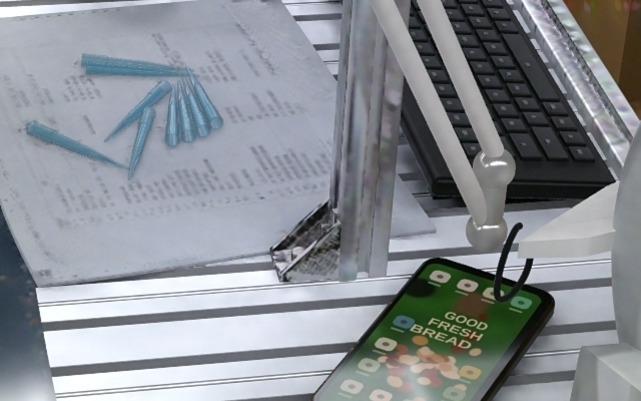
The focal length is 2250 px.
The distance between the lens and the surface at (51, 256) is 1.24m.
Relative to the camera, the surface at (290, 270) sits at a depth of 1.23m.
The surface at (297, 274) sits 1.23m from the camera.
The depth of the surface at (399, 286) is 1.24m.
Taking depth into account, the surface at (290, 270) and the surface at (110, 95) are 0.22m apart.
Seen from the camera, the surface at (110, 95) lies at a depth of 1.39m.
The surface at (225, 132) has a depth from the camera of 1.36m.
